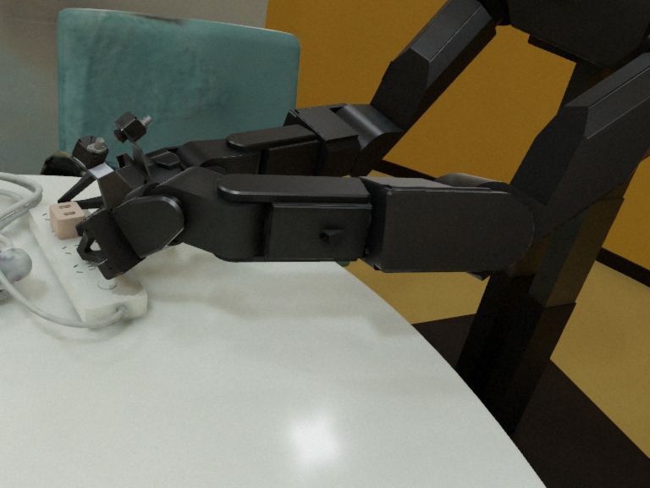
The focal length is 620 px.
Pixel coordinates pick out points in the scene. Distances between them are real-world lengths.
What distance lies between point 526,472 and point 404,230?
0.27 meters

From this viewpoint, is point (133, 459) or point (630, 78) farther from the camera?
point (630, 78)

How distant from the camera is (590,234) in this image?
1044mm

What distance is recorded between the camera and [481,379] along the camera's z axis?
133.3cm

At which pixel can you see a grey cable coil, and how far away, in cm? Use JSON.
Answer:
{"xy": [36, 195], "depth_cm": 80.4}

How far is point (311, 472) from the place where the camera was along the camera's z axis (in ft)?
1.87

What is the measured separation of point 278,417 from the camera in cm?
61.8

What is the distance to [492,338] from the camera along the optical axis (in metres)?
1.26

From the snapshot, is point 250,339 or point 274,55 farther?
point 274,55

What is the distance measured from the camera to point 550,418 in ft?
4.52

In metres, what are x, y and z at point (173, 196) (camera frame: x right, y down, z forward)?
(-0.145, -0.045, 0.593)

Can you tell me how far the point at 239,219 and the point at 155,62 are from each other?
0.79 m

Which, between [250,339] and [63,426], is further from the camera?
[250,339]

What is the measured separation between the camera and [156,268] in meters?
0.79

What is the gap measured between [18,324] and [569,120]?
64.0 centimetres

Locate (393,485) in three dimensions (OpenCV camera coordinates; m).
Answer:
(0.063, 0.223, 0.572)

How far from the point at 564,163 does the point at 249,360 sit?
1.316 feet

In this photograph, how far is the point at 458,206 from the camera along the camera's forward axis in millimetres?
606
